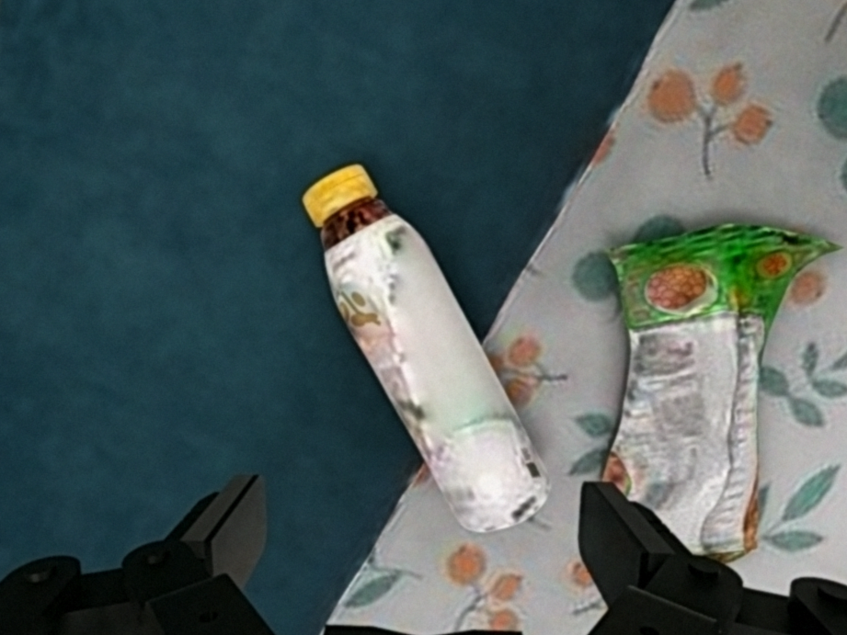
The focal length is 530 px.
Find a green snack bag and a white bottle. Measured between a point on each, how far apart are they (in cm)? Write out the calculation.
Green snack bag: at (682, 361), depth: about 30.5 cm
White bottle: at (500, 467), depth: about 28.6 cm
Gap across the image: about 12.4 cm
Depth gap = 30.5 - 28.6 = 1.9 cm
Distance = sqrt(gap across the image^2 + depth gap^2) = sqrt(12.4^2 + 1.9^2) = 12.5 cm
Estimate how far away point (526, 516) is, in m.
0.290
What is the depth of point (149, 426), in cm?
35.9
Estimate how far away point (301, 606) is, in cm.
37.5
